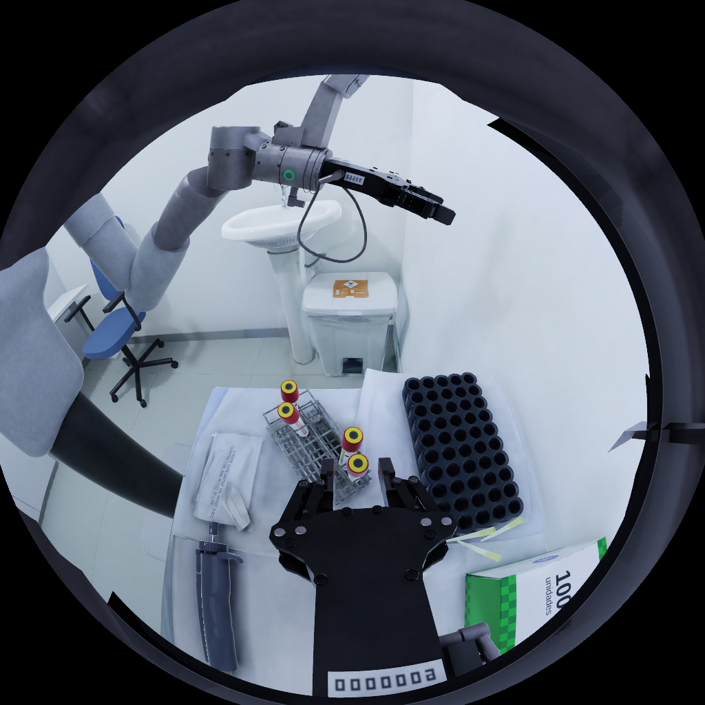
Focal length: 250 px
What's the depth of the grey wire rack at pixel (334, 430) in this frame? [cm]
From where the picture was taken, the grey wire rack at pixel (334, 430) is about 26.0 cm away.
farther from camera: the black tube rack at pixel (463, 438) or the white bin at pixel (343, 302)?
Measured from the camera, the farther of the black tube rack at pixel (463, 438) and the white bin at pixel (343, 302) is the white bin.
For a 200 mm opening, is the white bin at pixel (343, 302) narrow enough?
nope
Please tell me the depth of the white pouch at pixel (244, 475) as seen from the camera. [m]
The white pouch at pixel (244, 475) lies at roughly 0.231 m from the camera.
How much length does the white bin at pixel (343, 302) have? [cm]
Taking its longest dimension, the white bin at pixel (343, 302) measures about 49.6 cm.
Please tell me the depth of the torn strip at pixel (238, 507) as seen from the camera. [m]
The depth of the torn strip at pixel (238, 507) is 0.203 m.
